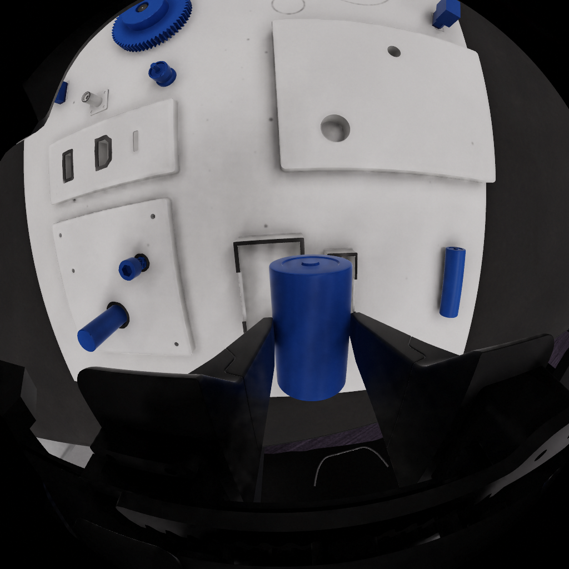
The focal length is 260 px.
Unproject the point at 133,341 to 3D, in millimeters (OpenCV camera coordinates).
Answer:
(-115, 44, 175)

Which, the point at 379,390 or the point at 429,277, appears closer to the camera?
the point at 379,390

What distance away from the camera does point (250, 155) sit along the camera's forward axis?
0.145m

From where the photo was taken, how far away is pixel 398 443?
65 millimetres

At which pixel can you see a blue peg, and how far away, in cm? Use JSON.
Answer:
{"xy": [91, 342], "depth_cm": 13.0}

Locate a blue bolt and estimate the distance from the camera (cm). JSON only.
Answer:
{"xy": [127, 269], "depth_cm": 14.3}

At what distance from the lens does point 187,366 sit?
0.628 feet

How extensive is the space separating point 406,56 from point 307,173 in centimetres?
10.7

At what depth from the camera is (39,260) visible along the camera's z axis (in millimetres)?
164

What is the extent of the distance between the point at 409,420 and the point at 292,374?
0.180 feet

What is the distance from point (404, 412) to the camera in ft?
0.206

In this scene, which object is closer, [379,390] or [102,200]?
[379,390]

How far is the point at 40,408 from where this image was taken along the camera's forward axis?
24.0 centimetres

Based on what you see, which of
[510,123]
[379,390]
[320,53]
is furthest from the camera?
[510,123]

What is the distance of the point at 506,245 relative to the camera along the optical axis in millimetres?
168

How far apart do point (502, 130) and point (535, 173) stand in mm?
57

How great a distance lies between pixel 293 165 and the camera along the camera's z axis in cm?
13.5

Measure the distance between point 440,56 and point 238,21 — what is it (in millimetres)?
138

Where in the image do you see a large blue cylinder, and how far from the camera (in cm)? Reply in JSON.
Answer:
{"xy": [298, 332], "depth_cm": 9.7}

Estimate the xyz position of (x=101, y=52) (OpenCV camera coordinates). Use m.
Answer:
(-0.143, -0.181, 0.111)

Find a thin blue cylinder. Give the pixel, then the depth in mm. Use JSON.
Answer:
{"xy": [448, 305], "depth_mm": 162}
